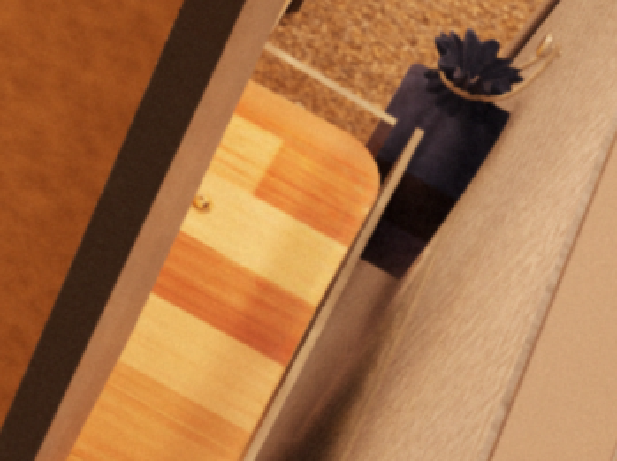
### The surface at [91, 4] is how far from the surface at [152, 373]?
That's roughly 317 millimeters.

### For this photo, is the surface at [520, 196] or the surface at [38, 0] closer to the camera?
The closer one is the surface at [38, 0].

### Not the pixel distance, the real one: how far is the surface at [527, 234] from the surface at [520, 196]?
Best guess: 49 millimeters.

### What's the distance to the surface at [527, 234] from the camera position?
Estimated at 636 millimeters.

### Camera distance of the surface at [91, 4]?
The camera is 416 millimeters from the surface at [91, 4].

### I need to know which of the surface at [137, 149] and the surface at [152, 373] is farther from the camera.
the surface at [152, 373]

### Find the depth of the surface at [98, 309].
I'd say 416 millimeters.

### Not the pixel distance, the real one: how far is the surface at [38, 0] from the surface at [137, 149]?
About 62 millimeters, straight-line.

